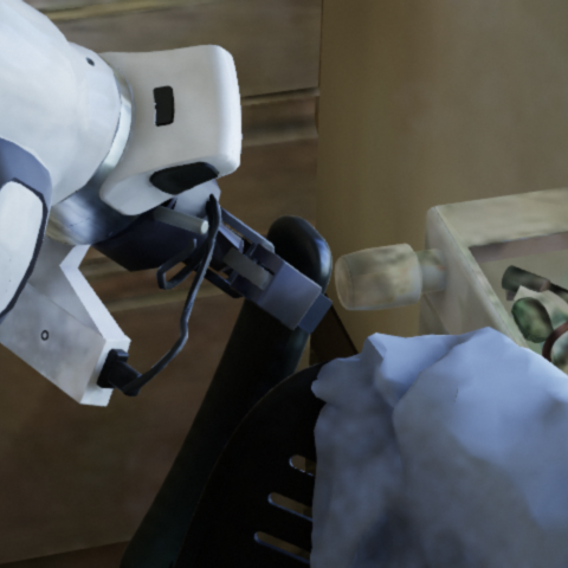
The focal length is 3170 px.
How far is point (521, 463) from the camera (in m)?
1.565
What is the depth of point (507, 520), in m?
1.553
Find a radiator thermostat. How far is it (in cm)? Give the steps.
Location: (367, 285)
Opposite edges: (336, 284), (446, 268)
Apparent size = sqrt((446 - 336)**2 + (284 - 268)**2) = 111 px
Real size ~ 7.8 cm
Distance from the camera = focal length * real size / apparent size = 3170 * 7.8 / 111 = 222.8 cm
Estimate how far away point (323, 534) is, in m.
1.663
